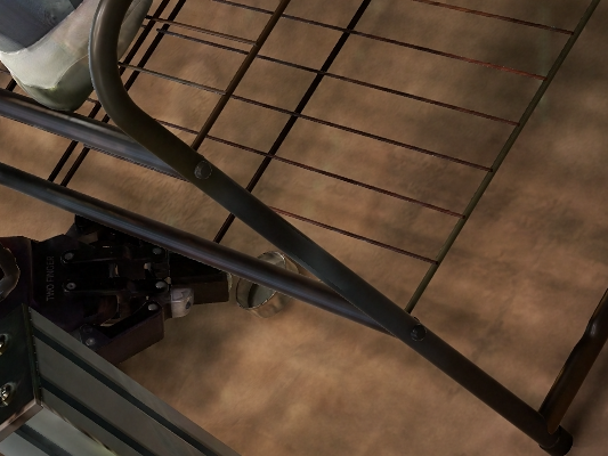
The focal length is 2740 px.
(1) The shoe rack at (135,131): less than 3 meters from camera?
Solution: Yep.
(2) Estimate the camera's range to point (62,350).
Solution: ~1.51 meters.
(3) How far does point (486,155) lie from the point of view of this shot?
Solution: ~1.74 meters.
(4) Range to point (59,195)?
Solution: ~1.77 meters.
(5) From the shoe rack at (135,131), how far is point (59,195)?
Solution: ~0.44 meters.
(6) Point (545,444) is how far from point (486,155)?
Solution: ~0.26 meters.
